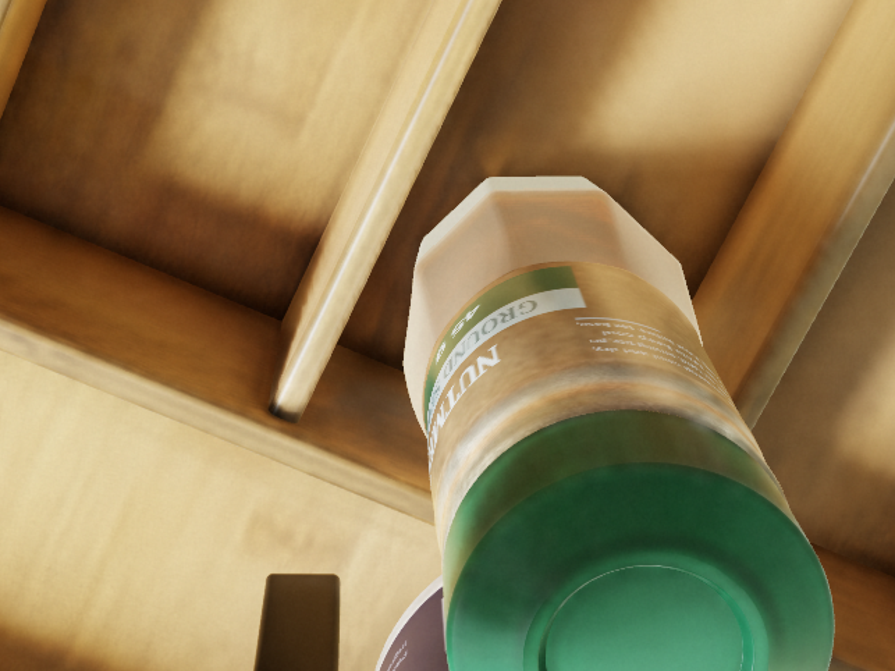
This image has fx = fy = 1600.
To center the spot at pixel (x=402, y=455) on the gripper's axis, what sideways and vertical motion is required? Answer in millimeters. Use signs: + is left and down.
23, 10
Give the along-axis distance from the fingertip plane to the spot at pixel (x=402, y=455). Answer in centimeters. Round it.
9
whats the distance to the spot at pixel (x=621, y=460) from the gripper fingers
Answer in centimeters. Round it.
2
